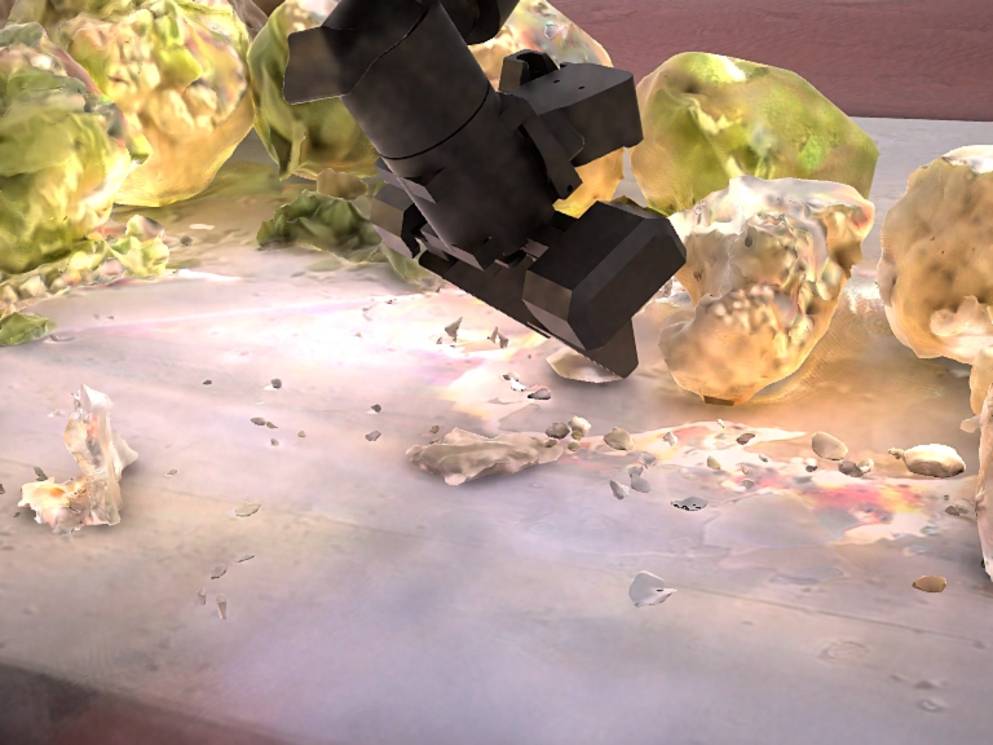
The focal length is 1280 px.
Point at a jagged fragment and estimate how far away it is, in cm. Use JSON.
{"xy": [93, 439], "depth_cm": 52.0}
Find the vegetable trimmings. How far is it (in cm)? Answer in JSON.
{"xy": [136, 248], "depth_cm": 86.2}
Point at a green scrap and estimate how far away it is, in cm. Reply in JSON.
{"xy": [25, 325], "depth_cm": 73.6}
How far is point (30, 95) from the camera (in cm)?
75.9
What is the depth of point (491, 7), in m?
0.55
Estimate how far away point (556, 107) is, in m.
0.56
